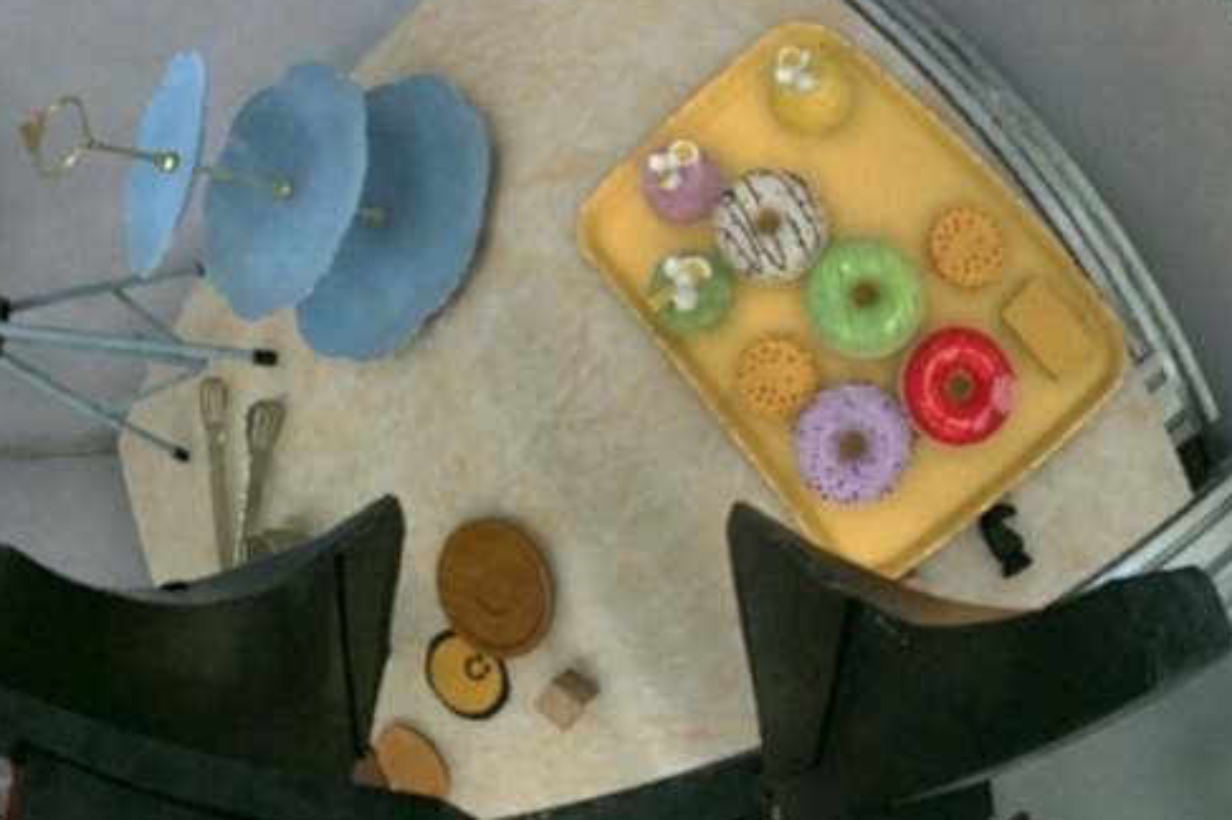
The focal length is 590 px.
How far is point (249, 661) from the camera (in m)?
0.07
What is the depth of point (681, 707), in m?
0.37
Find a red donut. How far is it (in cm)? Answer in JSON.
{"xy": [954, 355], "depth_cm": 27.2}
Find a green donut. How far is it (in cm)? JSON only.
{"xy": [884, 312], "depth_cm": 28.8}
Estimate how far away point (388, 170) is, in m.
0.48
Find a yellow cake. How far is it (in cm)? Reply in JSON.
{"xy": [815, 105], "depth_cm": 29.8}
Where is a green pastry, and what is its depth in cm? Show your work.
Pixel: (681, 287)
Opposite edges: (662, 260), (723, 321)
Apparent size = √((723 − 662)² + (321 − 260)²) = 86 px
Real size ≈ 5.1 cm
Depth = focal length × real size ÷ apparent size = 590 × 5.1 ÷ 86 = 35.0 cm
